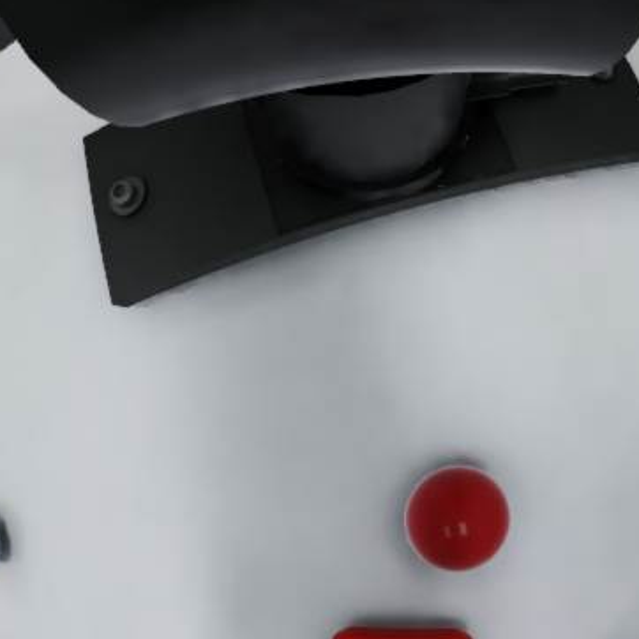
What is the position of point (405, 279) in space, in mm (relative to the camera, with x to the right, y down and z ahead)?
(29, -14, 162)

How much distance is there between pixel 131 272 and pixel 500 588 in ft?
0.58

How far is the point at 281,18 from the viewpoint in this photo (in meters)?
0.04

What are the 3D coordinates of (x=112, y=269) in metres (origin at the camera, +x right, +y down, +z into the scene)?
(-0.074, -0.020, 0.162)

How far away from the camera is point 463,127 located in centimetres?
13.8

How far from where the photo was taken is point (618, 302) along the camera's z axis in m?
0.15

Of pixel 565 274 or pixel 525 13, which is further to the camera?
pixel 565 274

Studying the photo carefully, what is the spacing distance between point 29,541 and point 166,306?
0.433 ft

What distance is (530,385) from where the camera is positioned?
0.15 metres

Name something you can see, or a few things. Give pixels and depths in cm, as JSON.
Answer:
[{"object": "red ball", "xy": [458, 533], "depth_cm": 11.9}]

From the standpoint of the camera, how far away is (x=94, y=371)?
0.18m

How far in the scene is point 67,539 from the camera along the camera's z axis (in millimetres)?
175

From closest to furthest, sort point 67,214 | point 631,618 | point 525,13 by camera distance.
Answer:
1. point 525,13
2. point 631,618
3. point 67,214

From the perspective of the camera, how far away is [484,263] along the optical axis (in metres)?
0.16

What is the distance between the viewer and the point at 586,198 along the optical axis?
0.15 m

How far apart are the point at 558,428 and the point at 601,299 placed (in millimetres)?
48

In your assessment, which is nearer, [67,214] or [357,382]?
[357,382]
